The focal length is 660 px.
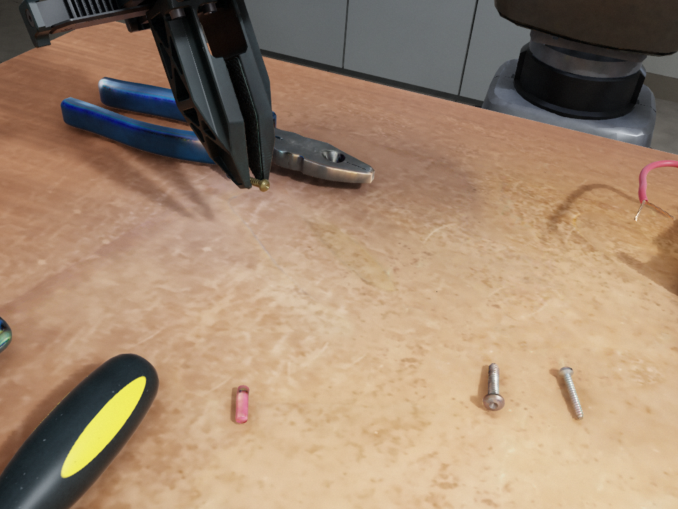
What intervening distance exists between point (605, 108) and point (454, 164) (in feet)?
0.58

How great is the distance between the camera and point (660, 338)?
0.28m

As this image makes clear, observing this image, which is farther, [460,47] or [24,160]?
[460,47]

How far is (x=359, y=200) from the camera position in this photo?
0.35 m

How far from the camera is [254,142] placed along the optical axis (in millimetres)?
277

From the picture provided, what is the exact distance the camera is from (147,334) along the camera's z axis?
0.864ft

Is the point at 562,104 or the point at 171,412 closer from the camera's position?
the point at 171,412

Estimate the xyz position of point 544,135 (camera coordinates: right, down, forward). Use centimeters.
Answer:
(13.2, -7.6, 42.2)

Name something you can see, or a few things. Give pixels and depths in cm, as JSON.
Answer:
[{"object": "red wire", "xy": [642, 174], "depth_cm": 32.1}, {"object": "metal screw", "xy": [498, 401], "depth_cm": 24.0}, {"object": "silver screw", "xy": [567, 378], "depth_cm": 25.5}, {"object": "small pink wire scrap", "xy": [240, 404], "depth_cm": 23.4}, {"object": "blue handled pliers", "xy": [96, 121], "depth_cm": 37.1}]

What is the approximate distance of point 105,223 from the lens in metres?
0.32

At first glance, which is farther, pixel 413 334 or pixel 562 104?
pixel 562 104

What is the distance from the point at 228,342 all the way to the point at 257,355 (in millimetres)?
14

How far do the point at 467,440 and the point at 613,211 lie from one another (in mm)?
185

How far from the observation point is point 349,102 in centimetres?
43.9

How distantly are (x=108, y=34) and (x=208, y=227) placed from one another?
0.847 feet

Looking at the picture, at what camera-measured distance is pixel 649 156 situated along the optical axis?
410 millimetres

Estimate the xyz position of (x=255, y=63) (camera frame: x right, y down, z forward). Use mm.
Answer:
(-33, -76, 266)

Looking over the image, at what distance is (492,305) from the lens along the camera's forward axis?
11.46 inches
